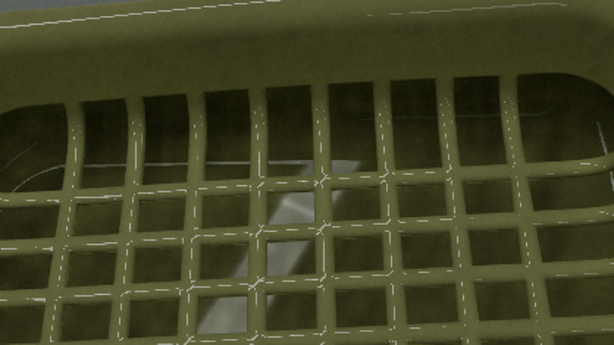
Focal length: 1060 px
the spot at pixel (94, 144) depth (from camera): 18.6 cm
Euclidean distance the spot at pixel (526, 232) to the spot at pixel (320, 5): 4.5 cm
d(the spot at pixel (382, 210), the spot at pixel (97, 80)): 4.9 cm
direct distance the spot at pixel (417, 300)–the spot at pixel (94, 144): 6.3 cm
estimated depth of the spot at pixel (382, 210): 15.8 cm
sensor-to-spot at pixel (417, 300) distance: 16.5 cm
